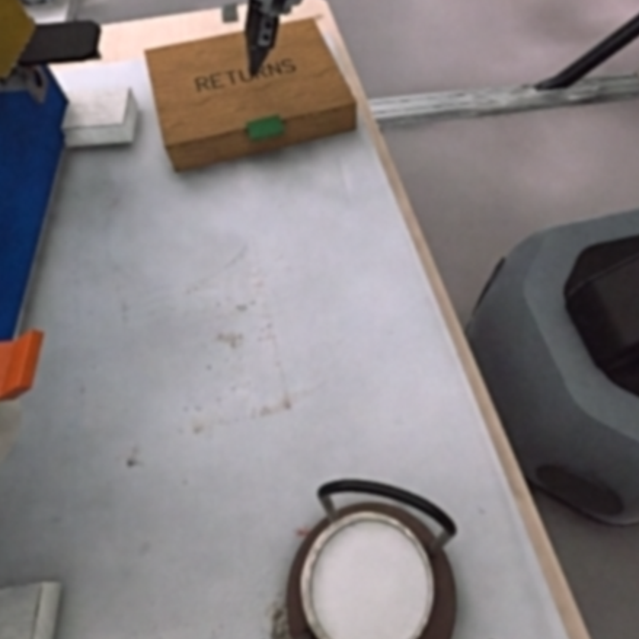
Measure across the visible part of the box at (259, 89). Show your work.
Actual span ≈ 19.5 cm
Edge pixels: (157, 112), (341, 71)
Apparent span = √((341 − 157)² + (112 − 71)²) = 189 px
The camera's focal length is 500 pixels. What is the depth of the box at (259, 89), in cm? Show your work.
Distance from the camera = focal length × actual span / apparent span = 500 × 19.5 / 189 = 51.6 cm
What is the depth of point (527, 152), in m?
1.417
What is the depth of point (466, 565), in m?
0.332
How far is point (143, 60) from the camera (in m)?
0.612
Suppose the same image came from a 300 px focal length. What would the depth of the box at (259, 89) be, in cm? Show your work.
Distance from the camera = focal length × actual span / apparent span = 300 × 19.5 / 189 = 31.0 cm
